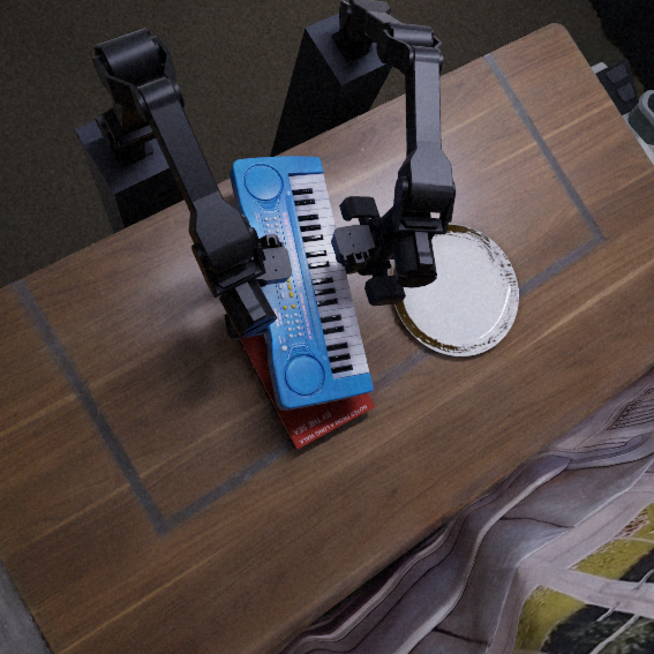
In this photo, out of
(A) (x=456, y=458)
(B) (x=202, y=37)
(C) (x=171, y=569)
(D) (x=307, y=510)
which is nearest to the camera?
(C) (x=171, y=569)

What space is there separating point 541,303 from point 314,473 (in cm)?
56.8

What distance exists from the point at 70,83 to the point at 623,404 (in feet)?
6.221

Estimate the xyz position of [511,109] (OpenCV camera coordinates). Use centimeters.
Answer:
(39.1, -46.3, 127.3)

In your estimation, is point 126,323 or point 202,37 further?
point 202,37

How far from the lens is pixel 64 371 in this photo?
981 mm

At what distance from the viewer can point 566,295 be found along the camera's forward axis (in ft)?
3.996

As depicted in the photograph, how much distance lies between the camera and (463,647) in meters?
0.731

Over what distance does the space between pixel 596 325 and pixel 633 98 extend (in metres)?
1.271

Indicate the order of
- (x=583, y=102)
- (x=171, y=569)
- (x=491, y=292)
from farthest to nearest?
(x=583, y=102) → (x=491, y=292) → (x=171, y=569)

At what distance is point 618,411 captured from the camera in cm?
110.0

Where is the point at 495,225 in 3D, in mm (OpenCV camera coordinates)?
(341, -205, 1212)

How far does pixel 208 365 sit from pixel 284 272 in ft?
0.858

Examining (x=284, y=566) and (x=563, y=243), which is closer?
(x=284, y=566)

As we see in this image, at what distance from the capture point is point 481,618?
73.2 cm

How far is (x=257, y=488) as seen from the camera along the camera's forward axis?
1015 mm

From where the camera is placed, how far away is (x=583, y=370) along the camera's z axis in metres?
1.194

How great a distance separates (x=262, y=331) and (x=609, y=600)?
0.547m

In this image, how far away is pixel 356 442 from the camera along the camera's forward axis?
1.068 metres

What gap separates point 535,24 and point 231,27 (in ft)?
4.042

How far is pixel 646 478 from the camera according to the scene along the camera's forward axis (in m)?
0.808

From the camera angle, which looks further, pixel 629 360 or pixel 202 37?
pixel 202 37

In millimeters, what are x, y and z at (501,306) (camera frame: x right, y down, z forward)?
(342, -41, 1178)
